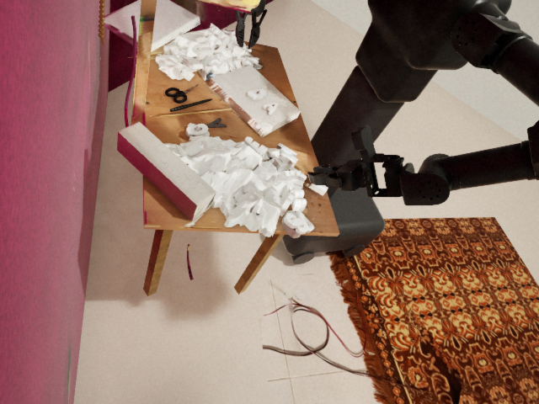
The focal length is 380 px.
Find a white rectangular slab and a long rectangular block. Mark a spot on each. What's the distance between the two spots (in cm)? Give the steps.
White rectangular slab: at (237, 87), depth ≈ 121.2 cm
Long rectangular block: at (148, 164), depth ≈ 89.0 cm
Gap across the image ≈ 32.8 cm
Depth gap = 121.2 - 89.0 = 32.2 cm
Straight-line distance = sqrt(gap across the image^2 + depth gap^2) = sqrt(32.8^2 + 32.2^2) = 46.0 cm
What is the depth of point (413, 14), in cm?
98.0
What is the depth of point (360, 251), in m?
1.817
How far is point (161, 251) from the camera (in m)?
1.175
